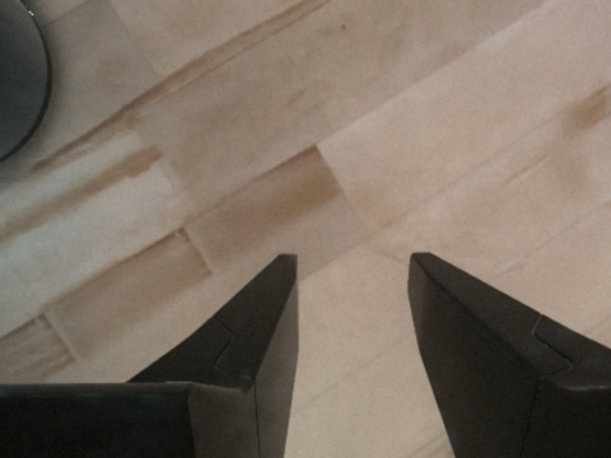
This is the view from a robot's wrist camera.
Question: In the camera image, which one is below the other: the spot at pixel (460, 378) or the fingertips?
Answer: In the camera image, the spot at pixel (460, 378) is below the fingertips.

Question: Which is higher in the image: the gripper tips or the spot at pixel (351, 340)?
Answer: The gripper tips are higher in the image.

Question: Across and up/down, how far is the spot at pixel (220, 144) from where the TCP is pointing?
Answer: About 4.3 centimeters left and 0.2 centimeters up.

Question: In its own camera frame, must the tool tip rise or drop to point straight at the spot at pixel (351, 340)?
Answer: Camera frame says down.

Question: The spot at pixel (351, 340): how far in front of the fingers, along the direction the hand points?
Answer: Around 7.6 centimeters to go.

